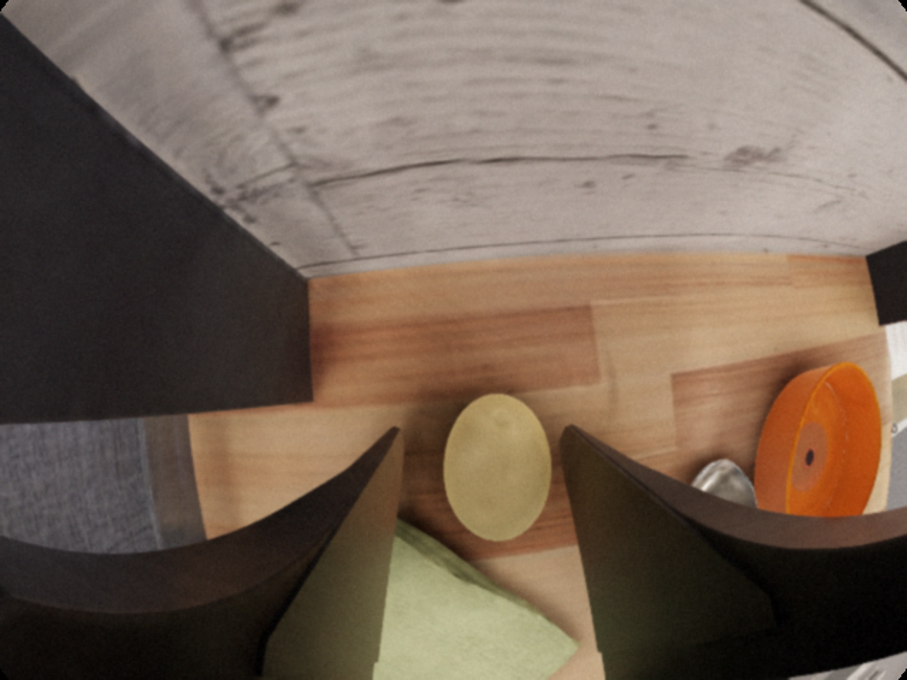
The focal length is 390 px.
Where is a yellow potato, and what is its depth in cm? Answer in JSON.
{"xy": [481, 488], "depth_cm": 10.0}
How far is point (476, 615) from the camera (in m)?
0.114
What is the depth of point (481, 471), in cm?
10.1
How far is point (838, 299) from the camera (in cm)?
13.9
